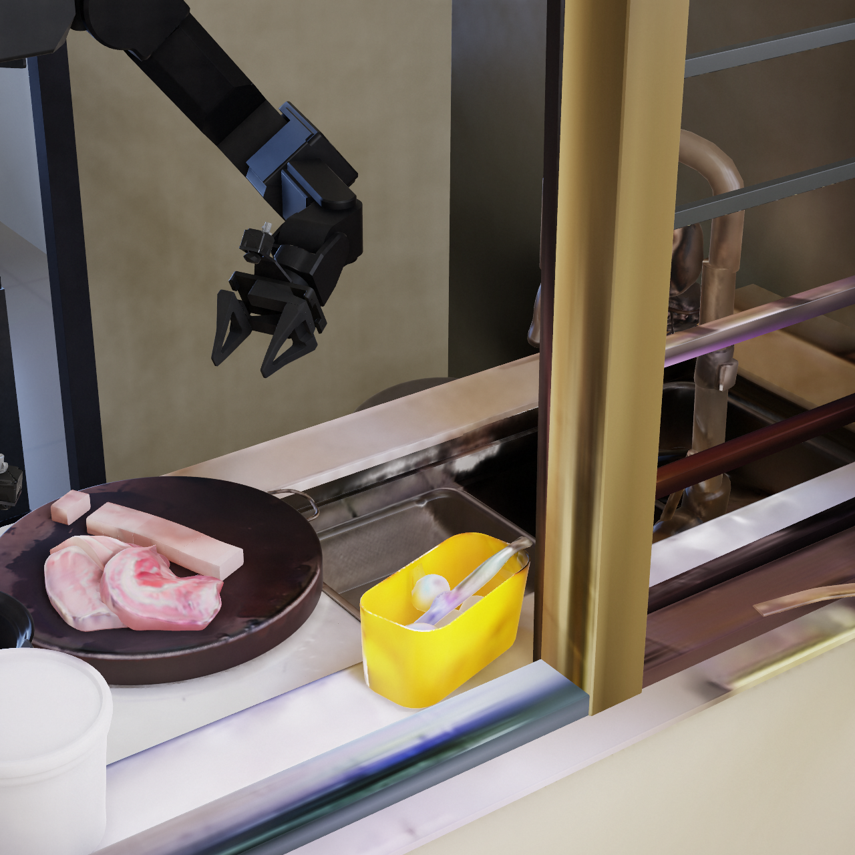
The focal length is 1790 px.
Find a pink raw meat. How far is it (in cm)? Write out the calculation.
Pixel: (140, 585)
Endpoints: (104, 566), (210, 622)
Span in pixels = √((210 − 104)² + (622 − 566)²) = 120 px
Physical span ≈ 11.4 cm
Depth = focal length × physical span / span in pixels = 1790 × 11.4 / 120 = 170.1 cm
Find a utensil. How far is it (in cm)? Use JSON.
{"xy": [451, 601], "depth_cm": 138.9}
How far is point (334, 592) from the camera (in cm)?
190.1
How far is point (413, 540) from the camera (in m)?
2.08
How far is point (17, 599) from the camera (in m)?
1.71
